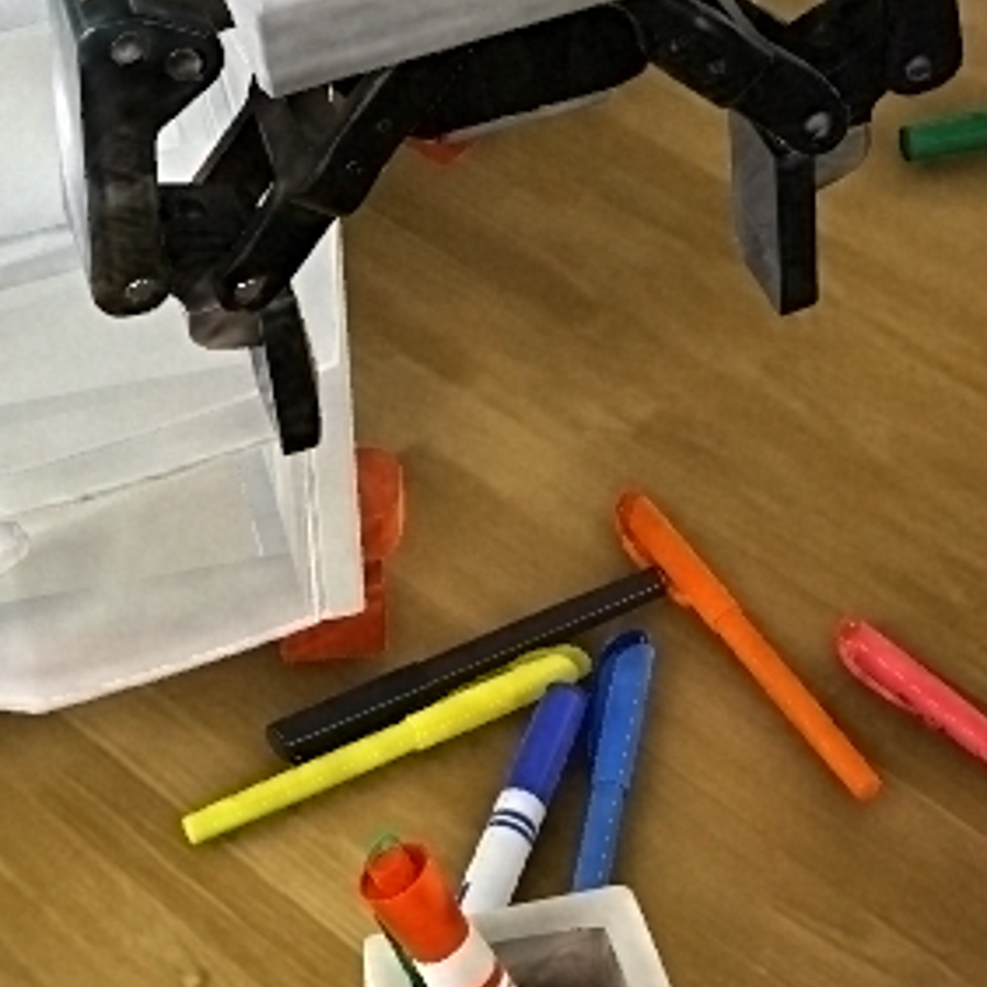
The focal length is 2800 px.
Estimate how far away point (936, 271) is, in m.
0.99
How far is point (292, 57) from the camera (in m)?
0.33
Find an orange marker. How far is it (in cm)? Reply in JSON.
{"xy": [817, 729], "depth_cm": 83.0}
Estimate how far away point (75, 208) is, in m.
0.46
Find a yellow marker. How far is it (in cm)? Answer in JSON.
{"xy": [239, 803], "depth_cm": 82.2}
